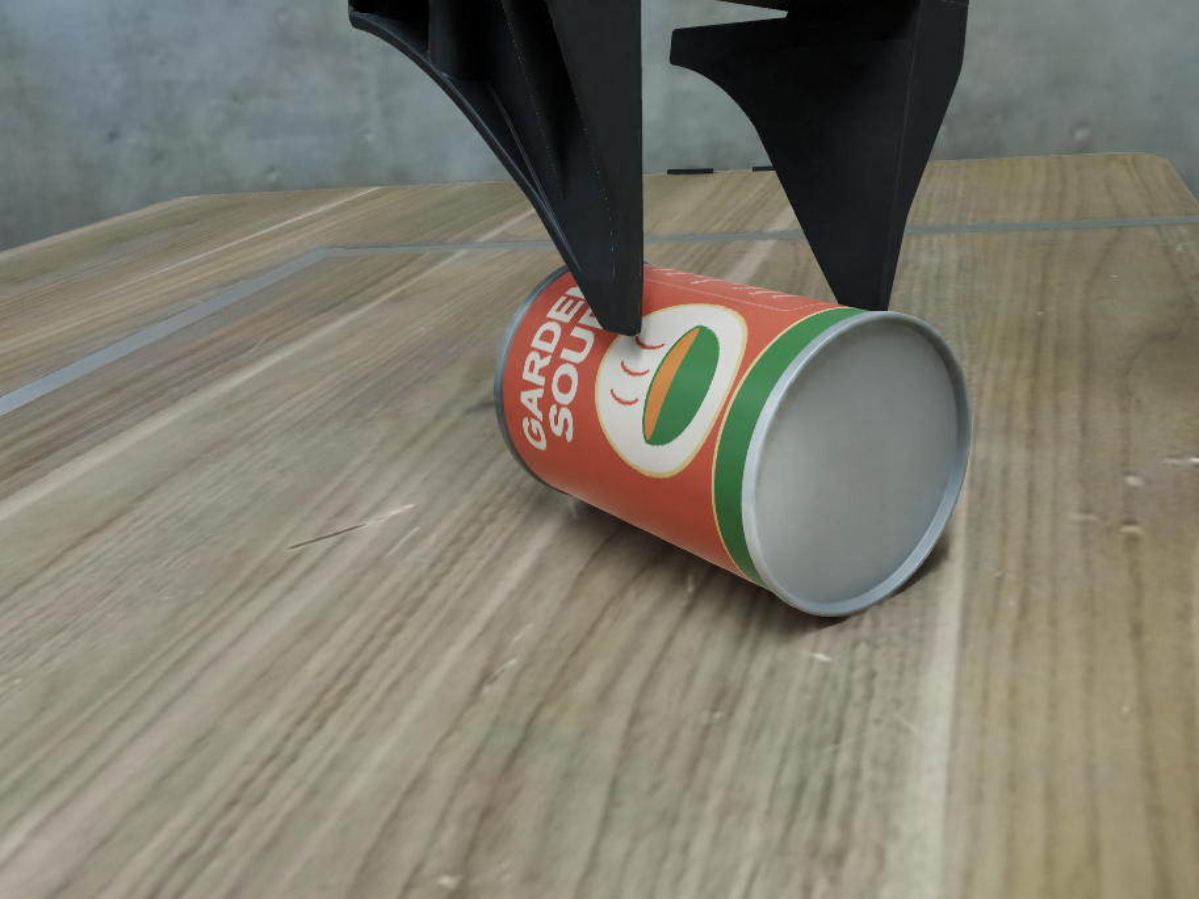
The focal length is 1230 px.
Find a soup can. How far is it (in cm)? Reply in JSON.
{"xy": [851, 448], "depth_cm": 26.4}
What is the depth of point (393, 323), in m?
0.552
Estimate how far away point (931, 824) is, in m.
0.208
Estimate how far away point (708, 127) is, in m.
0.876
